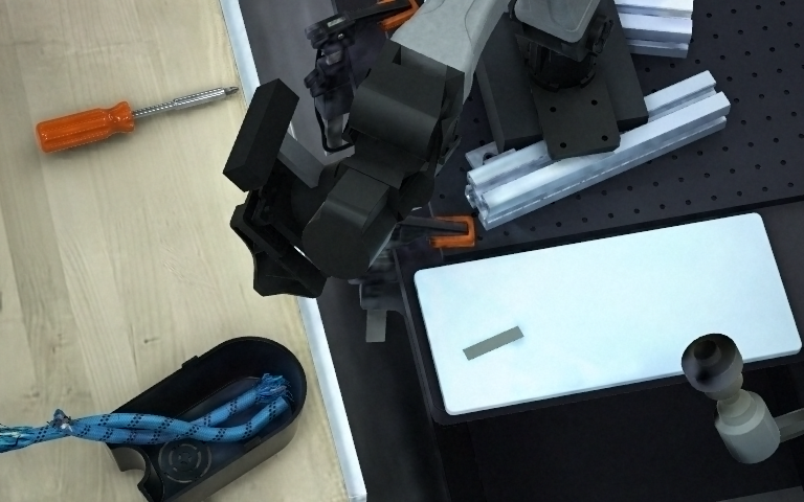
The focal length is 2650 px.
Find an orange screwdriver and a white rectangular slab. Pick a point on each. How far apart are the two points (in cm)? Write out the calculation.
Orange screwdriver: pixel (99, 117), depth ≈ 237.4 cm
White rectangular slab: pixel (519, 320), depth ≈ 246.0 cm
Offset in the image plane ≈ 42.1 cm
Depth offset = 246.0 − 237.4 = 8.6 cm
Distance = √(offset in the image plane² + depth offset²) = √(42.1² + 8.6²) = 43.0 cm
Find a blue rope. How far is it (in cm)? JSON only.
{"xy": [250, 428], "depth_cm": 224.5}
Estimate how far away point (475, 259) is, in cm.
250.1
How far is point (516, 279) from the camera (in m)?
2.481
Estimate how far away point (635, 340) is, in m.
2.455
